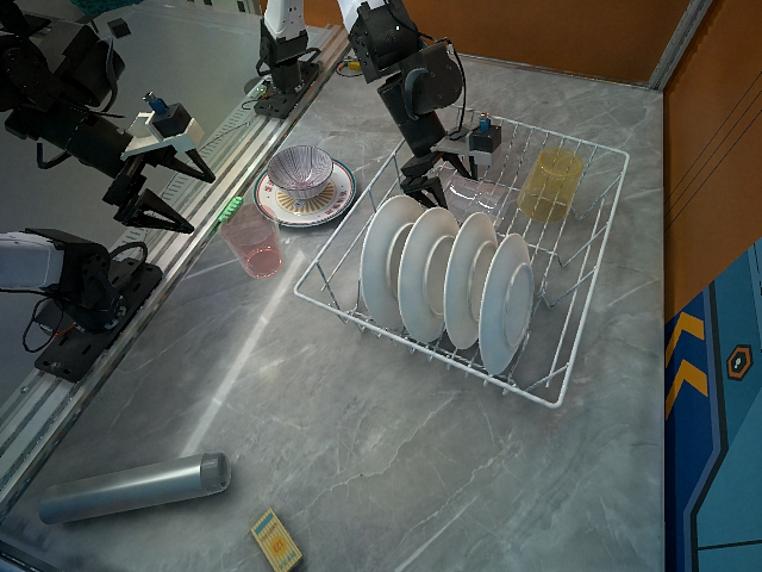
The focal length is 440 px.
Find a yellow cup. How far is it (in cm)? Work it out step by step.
Location: (551, 184)
Edge pixels: (536, 221), (565, 149)
Apparent size = √((565 − 536)² + (221 − 149)²) = 78 px
Real size ≈ 11.6 cm
Distance from the camera = focal length × real size / apparent size = 440 × 11.6 / 78 = 65.4 cm
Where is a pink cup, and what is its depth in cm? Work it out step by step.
Location: (263, 259)
Edge pixels: (237, 207), (279, 270)
Apparent size = √((279 − 237)² + (270 − 207)²) = 76 px
Real size ≈ 11.3 cm
Distance from the camera = focal length × real size / apparent size = 440 × 11.3 / 76 = 65.4 cm
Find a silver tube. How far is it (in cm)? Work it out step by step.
Location: (148, 482)
Edge pixels: (38, 507), (200, 475)
Apparent size = √((200 − 38)² + (507 − 475)²) = 165 px
Real size ≈ 17.3 cm
Distance from the camera = focal length × real size / apparent size = 440 × 17.3 / 165 = 46.1 cm
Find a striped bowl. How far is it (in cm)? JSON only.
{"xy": [298, 182], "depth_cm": 77.8}
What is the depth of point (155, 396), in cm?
58.3
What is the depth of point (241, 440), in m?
0.550
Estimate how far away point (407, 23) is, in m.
0.582
